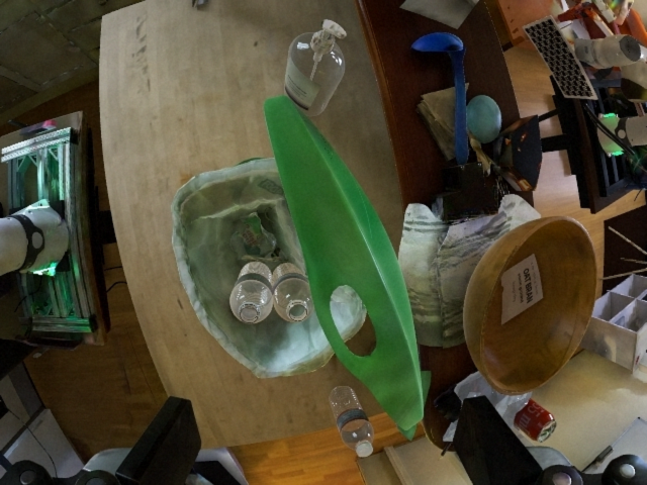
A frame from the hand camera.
est. distance the blue utensil at (461,142) to the black box at (471,204) (metres): 0.092
depth at the green lid at (393,374) (metres): 0.173
the wooden bowl at (531,306) / the green lid at (393,374) distance (metres): 0.470
the wooden bowl at (531,306) depth (from camera) (metres): 0.487
the blue utensil at (461,142) z-depth (metres): 0.412
the spot at pixel (535,382) z distance from camera (metres): 0.398
the black box at (471,204)/the spot at pixel (208,423) farther from lens: spot at pixel (208,423)
range to the spot at pixel (109,303) (metres): 1.345
